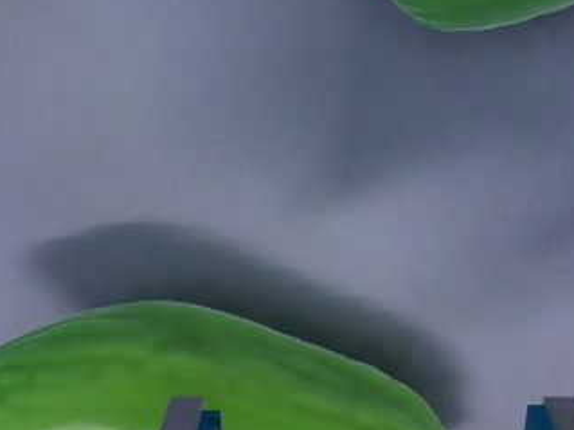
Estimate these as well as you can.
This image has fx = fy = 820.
How do pixel (351, 24) and pixel (33, 315) compare, which is closer to the camera?

Pixel (351, 24).

At what distance from the camera does pixel (261, 321) appear, in m?

Roughly 0.237 meters.

From the viewpoint of this shot, is pixel (475, 245) under 0.1 meters away?

No.

Pixel (213, 270) or pixel (378, 74), which one's closer?

Pixel (378, 74).

Work out how far pixel (427, 389) is from pixel (378, 74). [m]

Roughly 0.094 meters.

Could you estimate how far pixel (427, 389) is from the camera, in m?

Roughly 0.233 meters.

How much distance lies between pixel (261, 321) and pixel (213, 270), point to point, in m?

Roughly 0.020 meters.

Distance from pixel (33, 315) to pixel (475, 245), in m?

Roughly 0.138 meters.

